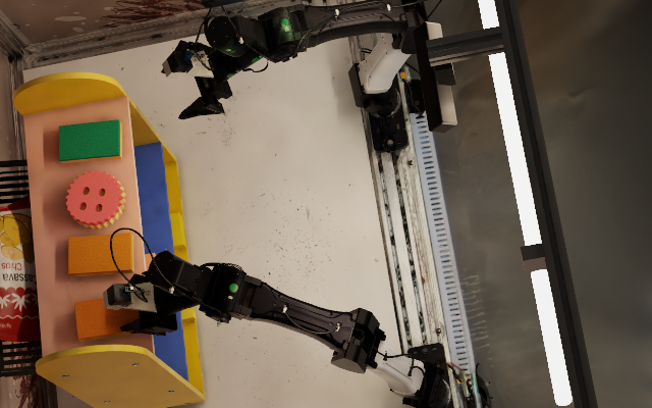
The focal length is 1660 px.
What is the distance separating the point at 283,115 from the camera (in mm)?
3431

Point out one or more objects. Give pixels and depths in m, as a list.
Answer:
- black basket [29, 371]: 2.965 m
- green cleaning sponge [100, 141]: 3.010 m

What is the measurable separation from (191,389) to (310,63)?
740mm

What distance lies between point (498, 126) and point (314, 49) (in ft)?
1.385

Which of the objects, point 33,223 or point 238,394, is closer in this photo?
point 33,223

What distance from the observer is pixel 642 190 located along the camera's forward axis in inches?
128.95

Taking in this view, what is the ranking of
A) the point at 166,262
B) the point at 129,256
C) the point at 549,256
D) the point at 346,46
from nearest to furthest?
the point at 549,256, the point at 166,262, the point at 129,256, the point at 346,46

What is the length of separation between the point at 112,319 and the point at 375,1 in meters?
0.728

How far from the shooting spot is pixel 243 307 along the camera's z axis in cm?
275.5

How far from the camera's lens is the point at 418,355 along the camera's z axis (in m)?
3.217

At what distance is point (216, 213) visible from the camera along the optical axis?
11.130 ft

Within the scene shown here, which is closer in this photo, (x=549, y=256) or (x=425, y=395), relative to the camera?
(x=549, y=256)

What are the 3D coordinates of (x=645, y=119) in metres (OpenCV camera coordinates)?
(0.637, -0.168, 3.315)

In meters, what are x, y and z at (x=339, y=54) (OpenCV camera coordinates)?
(0.029, -0.310, 3.452)

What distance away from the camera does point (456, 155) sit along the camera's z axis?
132.02 inches

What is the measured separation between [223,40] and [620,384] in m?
1.011

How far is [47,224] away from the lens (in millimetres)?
3002

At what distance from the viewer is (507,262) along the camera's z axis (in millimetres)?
3275
